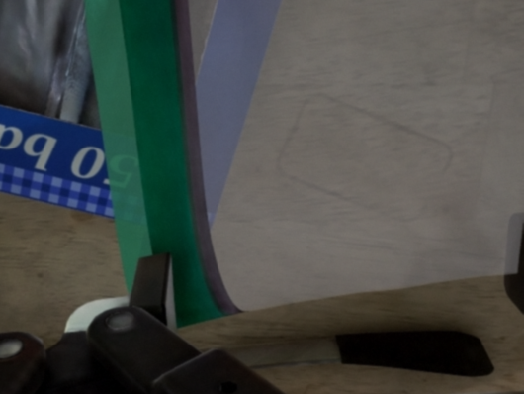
The black handled utensil at (x=417, y=346): still ahead of the fingertips after they advance 26 centimeters in the direction they face? (Y/N) Answer: N.
Relative to the TCP, is the black handled utensil at (x=417, y=346) off to the right? (Y/N) Answer: Y.
Using the camera on the wrist, should the hand be nudged up or down to point right at the black handled utensil at (x=417, y=346)? Answer: down
